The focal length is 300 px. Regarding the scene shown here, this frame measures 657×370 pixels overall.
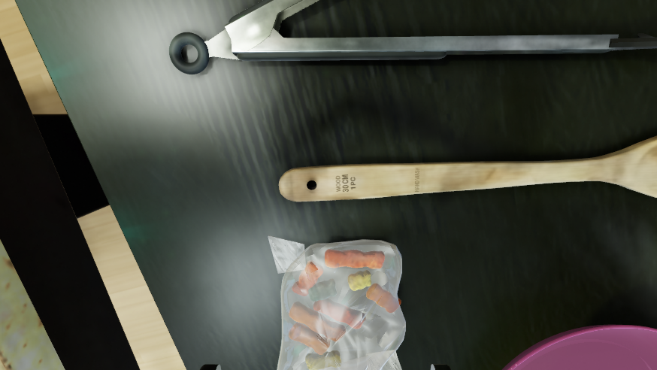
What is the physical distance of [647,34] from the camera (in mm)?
186

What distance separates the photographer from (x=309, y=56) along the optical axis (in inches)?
6.82

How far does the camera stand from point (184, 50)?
184 millimetres

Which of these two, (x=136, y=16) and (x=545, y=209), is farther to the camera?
(x=545, y=209)

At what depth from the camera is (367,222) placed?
21.1cm

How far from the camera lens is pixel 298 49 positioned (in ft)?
0.565

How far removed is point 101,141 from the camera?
0.644 feet

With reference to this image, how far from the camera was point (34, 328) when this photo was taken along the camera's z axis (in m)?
0.193

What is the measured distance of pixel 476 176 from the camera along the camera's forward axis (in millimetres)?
196

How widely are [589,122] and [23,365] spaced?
38.4 cm

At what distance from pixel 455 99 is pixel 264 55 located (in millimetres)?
120

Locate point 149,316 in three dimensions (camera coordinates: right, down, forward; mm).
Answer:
(-605, 446, 1021)

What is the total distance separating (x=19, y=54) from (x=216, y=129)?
1.052 metres

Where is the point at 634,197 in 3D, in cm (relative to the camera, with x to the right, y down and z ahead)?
(20.9, 0.9, 20.9)

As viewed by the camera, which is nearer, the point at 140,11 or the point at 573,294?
the point at 140,11

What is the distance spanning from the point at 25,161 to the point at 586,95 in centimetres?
38.2

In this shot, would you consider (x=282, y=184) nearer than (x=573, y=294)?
Yes
